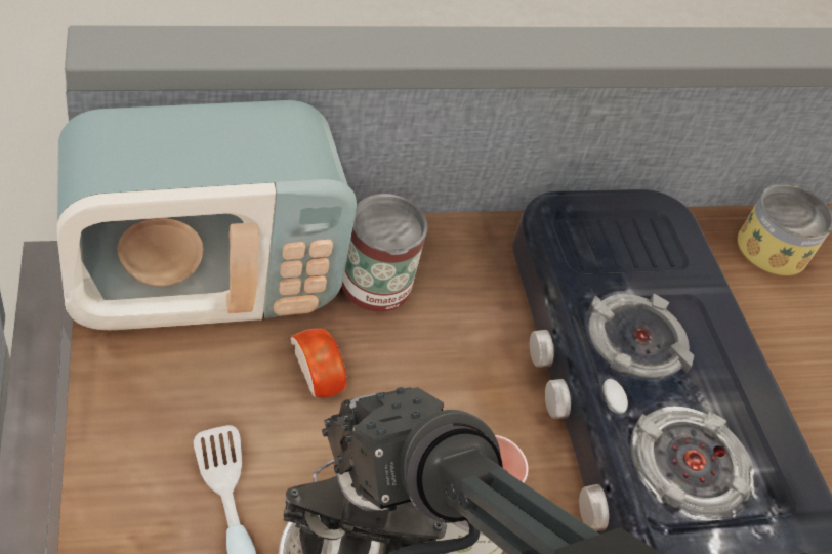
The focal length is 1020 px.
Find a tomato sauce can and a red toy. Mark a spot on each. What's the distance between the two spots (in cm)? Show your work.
Tomato sauce can: pixel (367, 275), depth ~ 82.1 cm
Red toy: pixel (317, 356), depth ~ 77.8 cm
Difference in the image plane ~ 7.1 cm
Depth difference = 82.1 - 77.8 = 4.3 cm
Total distance = sqrt(difference in the image plane**2 + depth difference**2) = sqrt(7.1**2 + 4.3**2) = 8.3 cm
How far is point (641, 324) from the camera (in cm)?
80.6
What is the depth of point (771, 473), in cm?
73.0
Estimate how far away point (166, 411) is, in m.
0.769
